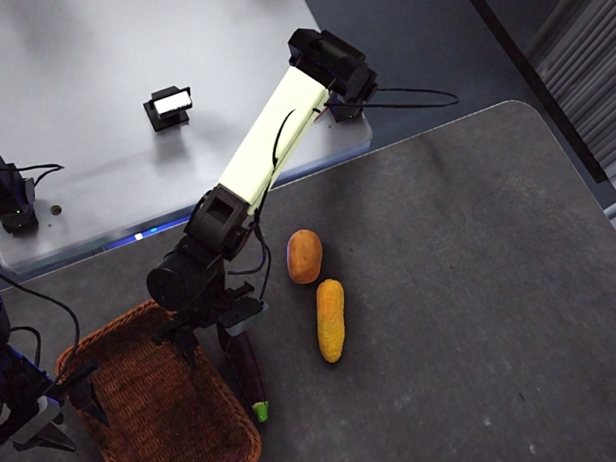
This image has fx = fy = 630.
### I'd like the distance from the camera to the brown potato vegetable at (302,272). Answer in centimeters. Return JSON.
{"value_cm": 100.8}

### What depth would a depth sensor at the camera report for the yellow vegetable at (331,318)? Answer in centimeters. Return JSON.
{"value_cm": 99.9}

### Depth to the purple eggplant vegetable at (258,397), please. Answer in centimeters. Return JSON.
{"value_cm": 94.0}

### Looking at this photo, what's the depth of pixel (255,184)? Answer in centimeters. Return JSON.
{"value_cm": 74.0}

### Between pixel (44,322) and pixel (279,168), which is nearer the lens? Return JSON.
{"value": "pixel (279,168)"}

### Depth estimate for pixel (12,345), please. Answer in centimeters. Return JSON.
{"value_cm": 94.3}

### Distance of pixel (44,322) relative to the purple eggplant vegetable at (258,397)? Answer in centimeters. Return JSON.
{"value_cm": 35.7}

